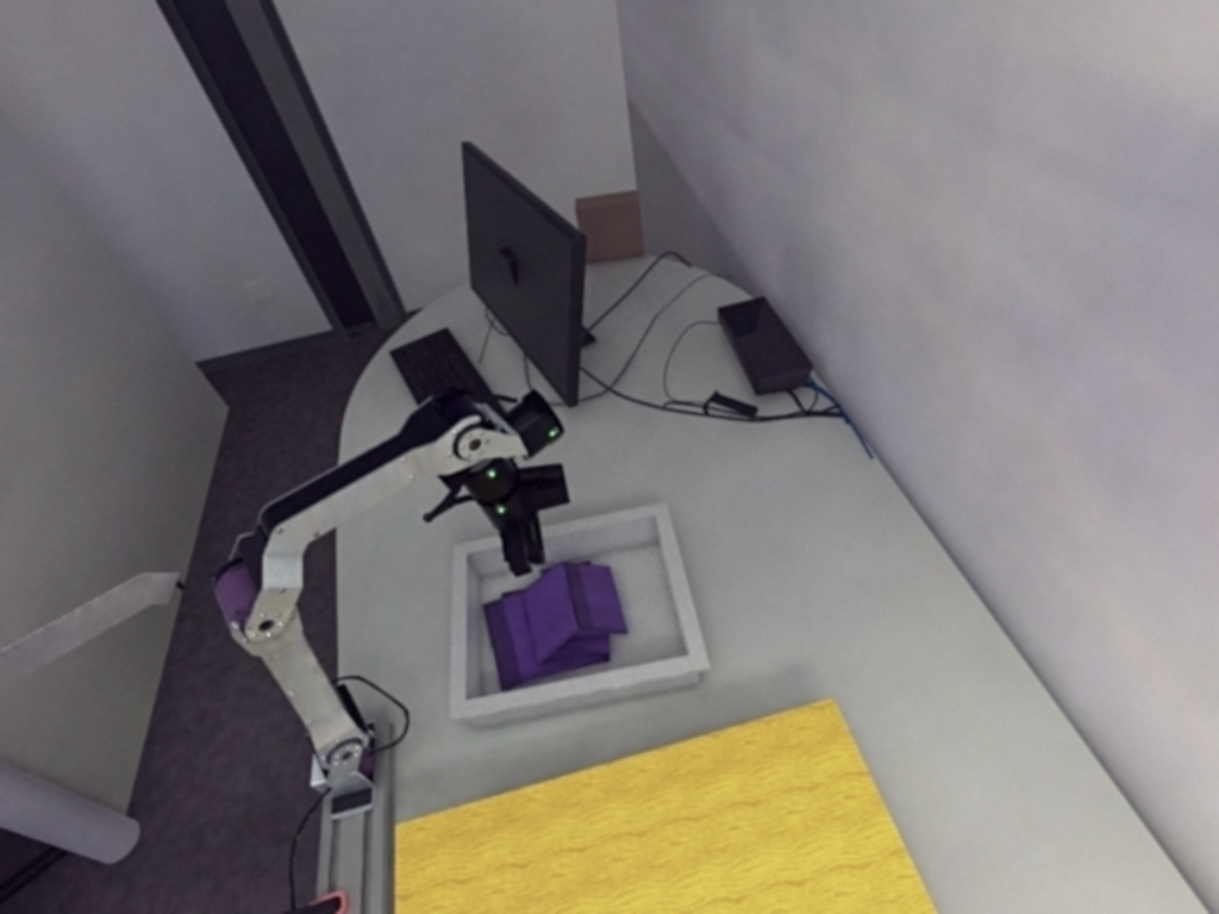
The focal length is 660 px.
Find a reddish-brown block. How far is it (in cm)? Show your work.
Location: (618, 219)
Edges: (605, 194), (614, 259)
Size in the image = sqrt((614 - 605)**2 + (259 - 194)**2) = 66 px
Real size ~ 15.8 cm
Distance = focal length * real size / size in the image = 660 * 15.8 / 66 = 158.0 cm
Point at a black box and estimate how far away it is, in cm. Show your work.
Location: (756, 327)
Edges: (738, 358), (790, 332)
Size in the image = sqrt((790 - 738)**2 + (358 - 332)**2) = 58 px
Real size ~ 11.9 cm
Distance = focal length * real size / size in the image = 660 * 11.9 / 58 = 135.4 cm
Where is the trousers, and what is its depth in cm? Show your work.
Location: (537, 637)
Edges: (489, 637), (620, 601)
Size in the image = sqrt((620 - 489)**2 + (637 - 601)**2) = 136 px
Real size ~ 20.6 cm
Distance = focal length * real size / size in the image = 660 * 20.6 / 136 = 100.0 cm
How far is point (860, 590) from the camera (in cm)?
98.6
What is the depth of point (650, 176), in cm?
245.0
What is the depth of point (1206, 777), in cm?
65.1
